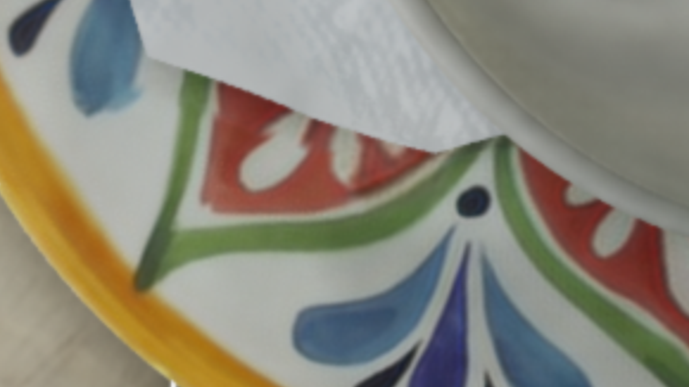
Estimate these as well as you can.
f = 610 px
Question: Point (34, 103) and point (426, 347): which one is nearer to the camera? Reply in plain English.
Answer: The closer one is point (34, 103).

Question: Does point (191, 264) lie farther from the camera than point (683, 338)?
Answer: no

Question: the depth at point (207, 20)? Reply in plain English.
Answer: Close to 4.3in.

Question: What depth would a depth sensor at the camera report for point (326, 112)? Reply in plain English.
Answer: It's 4.7in away.

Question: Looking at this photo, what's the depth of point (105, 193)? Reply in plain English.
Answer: 4.2in from the camera.

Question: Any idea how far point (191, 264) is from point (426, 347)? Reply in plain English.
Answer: My estimate is 2.0in.

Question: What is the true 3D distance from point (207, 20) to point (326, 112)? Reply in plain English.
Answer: Approximately 1.1in.

